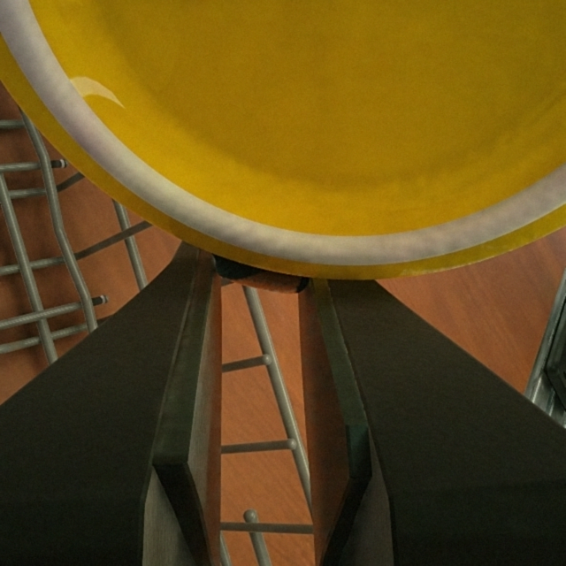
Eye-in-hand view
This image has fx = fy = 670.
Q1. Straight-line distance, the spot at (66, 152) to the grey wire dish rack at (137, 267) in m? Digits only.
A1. 0.183

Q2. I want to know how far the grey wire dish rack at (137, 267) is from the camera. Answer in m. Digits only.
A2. 0.257

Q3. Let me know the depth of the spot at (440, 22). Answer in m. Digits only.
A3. 0.064

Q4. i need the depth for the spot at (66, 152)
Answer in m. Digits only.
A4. 0.077

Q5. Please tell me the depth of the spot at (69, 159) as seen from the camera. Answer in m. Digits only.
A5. 0.078

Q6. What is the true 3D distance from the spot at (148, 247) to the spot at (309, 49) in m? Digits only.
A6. 0.255

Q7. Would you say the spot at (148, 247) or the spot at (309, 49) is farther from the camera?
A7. spot at (148, 247)

